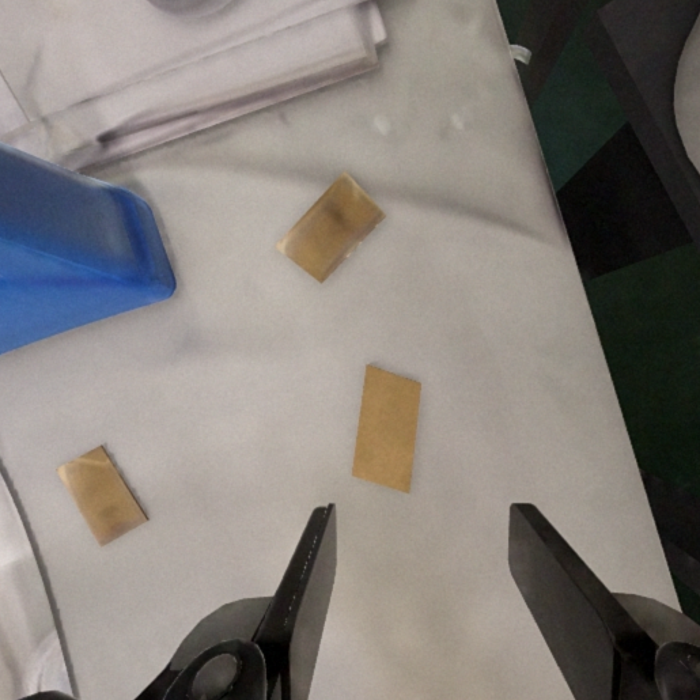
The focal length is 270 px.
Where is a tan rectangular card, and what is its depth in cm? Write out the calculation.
Pixel: (390, 405)
Edges: (380, 485), (395, 374)
Span in the image = √((395 − 380)² + (485 − 374)²) = 112 px
Actual span ≈ 7.6 cm
Distance = focal length × actual span / span in the image = 270 × 7.6 / 112 = 18.3 cm
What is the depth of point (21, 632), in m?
0.194
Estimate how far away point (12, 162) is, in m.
0.127
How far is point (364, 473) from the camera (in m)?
0.184
